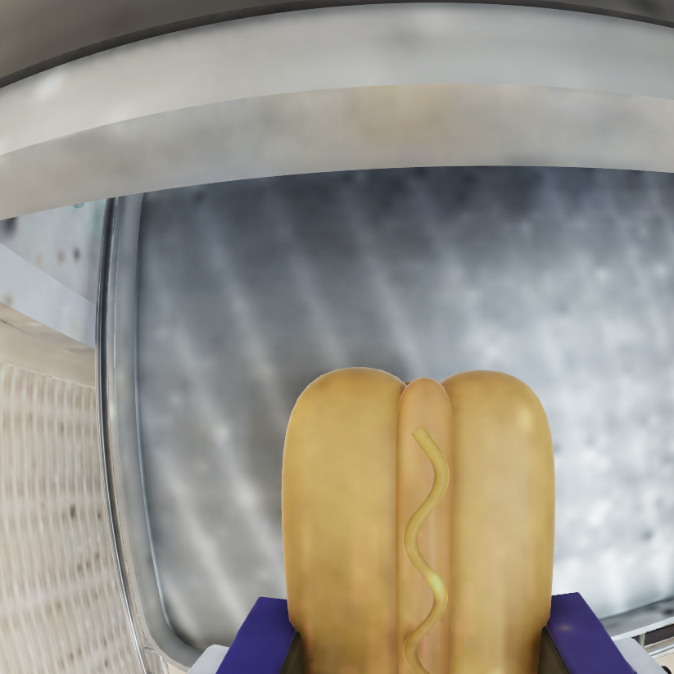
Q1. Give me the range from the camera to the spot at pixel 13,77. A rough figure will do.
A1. 6 centimetres

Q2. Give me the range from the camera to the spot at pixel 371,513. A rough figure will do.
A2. 7 centimetres

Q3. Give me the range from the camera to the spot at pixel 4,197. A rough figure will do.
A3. 7 centimetres

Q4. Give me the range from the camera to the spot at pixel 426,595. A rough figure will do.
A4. 7 centimetres

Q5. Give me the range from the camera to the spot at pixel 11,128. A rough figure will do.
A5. 6 centimetres

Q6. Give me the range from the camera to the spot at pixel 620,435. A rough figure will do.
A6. 14 centimetres

